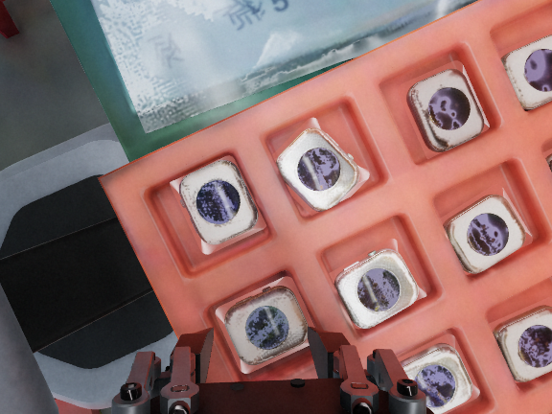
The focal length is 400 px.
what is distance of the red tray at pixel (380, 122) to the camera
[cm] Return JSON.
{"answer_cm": 23.9}
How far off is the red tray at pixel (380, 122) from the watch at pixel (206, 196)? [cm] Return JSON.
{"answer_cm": 11.2}
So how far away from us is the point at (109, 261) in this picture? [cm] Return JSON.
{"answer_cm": 58.8}
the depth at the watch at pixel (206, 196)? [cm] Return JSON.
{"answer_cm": 23.6}
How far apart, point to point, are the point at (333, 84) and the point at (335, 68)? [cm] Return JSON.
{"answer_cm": 1.0}
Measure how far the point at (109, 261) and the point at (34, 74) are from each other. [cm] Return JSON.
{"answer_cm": 66.2}
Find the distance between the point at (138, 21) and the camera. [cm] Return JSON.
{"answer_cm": 25.6}
